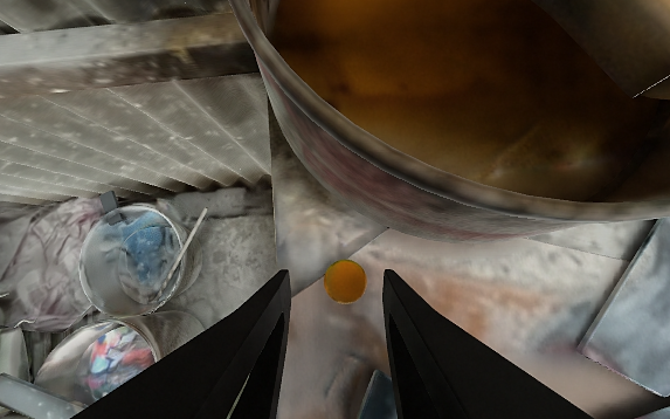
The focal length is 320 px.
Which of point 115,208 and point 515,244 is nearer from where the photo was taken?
point 515,244

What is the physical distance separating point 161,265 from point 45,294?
0.966 feet

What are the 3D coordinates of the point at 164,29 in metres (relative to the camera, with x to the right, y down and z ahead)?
(-0.135, -0.142, 0.248)

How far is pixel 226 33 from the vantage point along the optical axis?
248mm

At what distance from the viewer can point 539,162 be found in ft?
0.436

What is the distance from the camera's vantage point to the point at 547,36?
14.2 cm

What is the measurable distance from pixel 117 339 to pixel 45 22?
25.58 inches

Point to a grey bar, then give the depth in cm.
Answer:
(5,390), 59.6 cm

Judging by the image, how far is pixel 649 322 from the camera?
12.5cm

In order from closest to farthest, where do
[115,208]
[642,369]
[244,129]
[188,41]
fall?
[642,369] < [188,41] < [244,129] < [115,208]

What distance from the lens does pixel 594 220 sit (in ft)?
0.221

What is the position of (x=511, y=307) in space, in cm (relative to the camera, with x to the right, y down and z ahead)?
(7.2, 4.0, 13.2)

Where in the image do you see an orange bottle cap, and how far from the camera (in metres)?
[342,288], 0.131 metres

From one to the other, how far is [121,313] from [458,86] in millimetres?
885

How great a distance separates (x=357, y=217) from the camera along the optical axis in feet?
0.466

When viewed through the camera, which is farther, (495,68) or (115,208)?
(115,208)

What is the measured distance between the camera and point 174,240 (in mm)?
841

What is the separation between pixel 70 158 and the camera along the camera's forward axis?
563 millimetres

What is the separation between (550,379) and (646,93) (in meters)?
0.110

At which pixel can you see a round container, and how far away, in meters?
(98, 240), 0.799 meters
